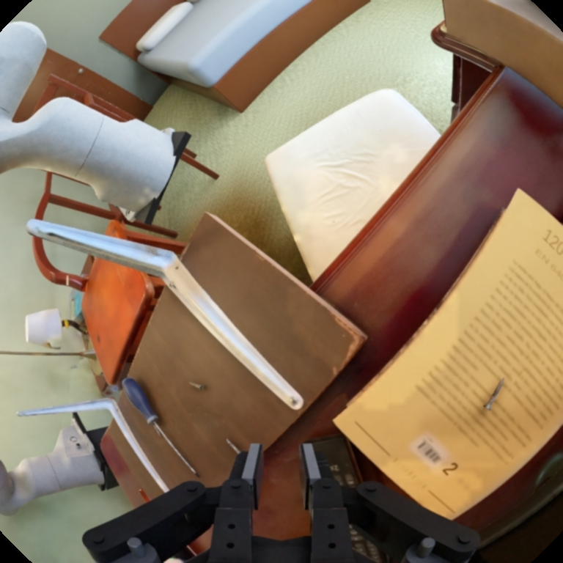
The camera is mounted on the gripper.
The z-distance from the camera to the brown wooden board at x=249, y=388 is 25cm.
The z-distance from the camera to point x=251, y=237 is 127cm.
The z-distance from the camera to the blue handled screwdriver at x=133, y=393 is 31cm.
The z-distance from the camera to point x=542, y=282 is 12cm.
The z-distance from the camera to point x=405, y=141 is 53cm.
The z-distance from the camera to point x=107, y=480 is 46cm.
